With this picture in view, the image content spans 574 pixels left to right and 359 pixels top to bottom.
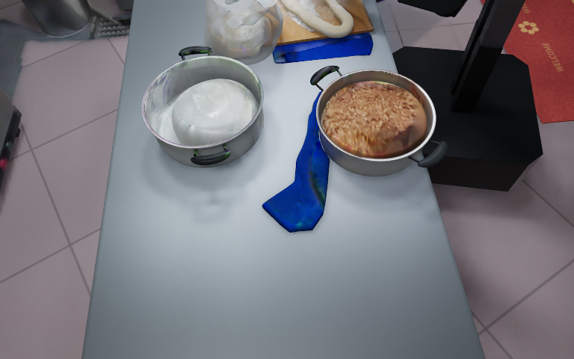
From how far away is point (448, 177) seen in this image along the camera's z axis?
1.855 metres

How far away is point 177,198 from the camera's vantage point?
107.1 cm

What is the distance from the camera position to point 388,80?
1.151 metres

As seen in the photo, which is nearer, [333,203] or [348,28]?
[333,203]

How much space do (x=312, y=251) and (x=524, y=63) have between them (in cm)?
156.3

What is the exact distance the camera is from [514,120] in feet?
5.943

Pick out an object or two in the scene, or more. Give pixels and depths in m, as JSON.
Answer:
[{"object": "steel pot", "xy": [399, 165], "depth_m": 1.040}, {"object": "blue cloth", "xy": [316, 49], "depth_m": 1.312}, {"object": "long cream dough rope", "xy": [312, 23], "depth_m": 1.320}, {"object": "crumpled blue rag", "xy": [288, 208], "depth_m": 1.027}]

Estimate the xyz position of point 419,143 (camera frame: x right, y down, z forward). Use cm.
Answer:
(31.8, -8.7, 105.7)

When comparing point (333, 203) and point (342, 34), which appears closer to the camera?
point (333, 203)

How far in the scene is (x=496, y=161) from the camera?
1.712m

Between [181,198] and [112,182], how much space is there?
188mm

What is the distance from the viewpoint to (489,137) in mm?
1770

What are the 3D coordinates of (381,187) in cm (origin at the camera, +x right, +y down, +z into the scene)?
(22.8, 1.9, 106.2)

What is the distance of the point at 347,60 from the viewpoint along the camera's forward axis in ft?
4.230

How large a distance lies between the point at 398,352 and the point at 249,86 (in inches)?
29.59

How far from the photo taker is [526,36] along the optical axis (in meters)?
2.404

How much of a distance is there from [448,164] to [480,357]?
3.421ft

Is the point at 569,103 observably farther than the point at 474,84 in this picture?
Yes
